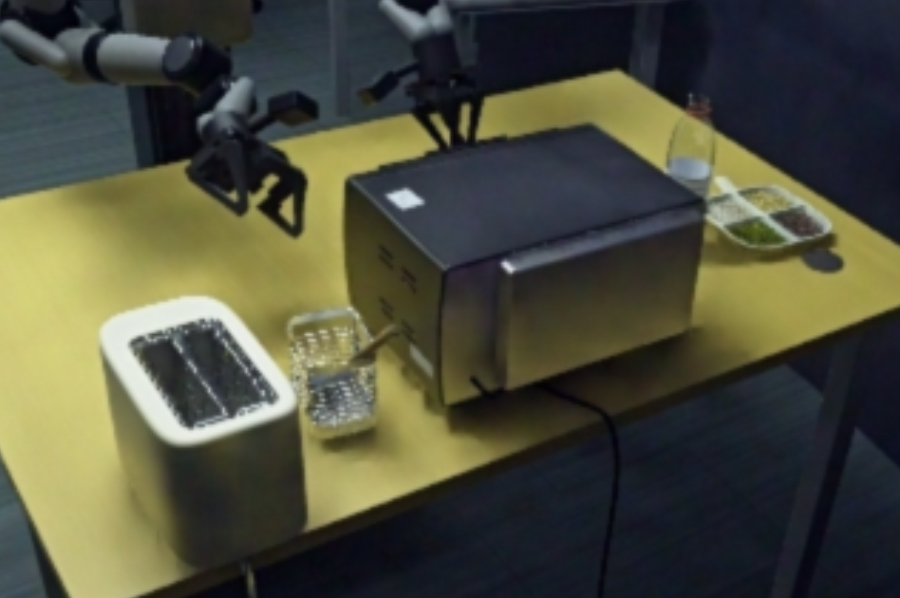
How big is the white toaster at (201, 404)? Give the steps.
True size ≈ 26.7 cm
Opposite edges: (175, 299), (240, 557)
Size in the image = sqrt((240 - 175)^2 + (557 - 299)^2) = 266 px
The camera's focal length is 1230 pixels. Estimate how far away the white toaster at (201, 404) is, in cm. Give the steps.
Distance = focal length * true size / size in the image = 1230 * 26.7 / 266 = 123.5 cm
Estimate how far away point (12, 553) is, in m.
2.158
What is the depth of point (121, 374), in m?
1.122
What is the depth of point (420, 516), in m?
2.308
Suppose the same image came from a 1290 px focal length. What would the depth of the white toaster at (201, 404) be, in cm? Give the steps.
Distance = focal length * true size / size in the image = 1290 * 26.7 / 266 = 129.5 cm
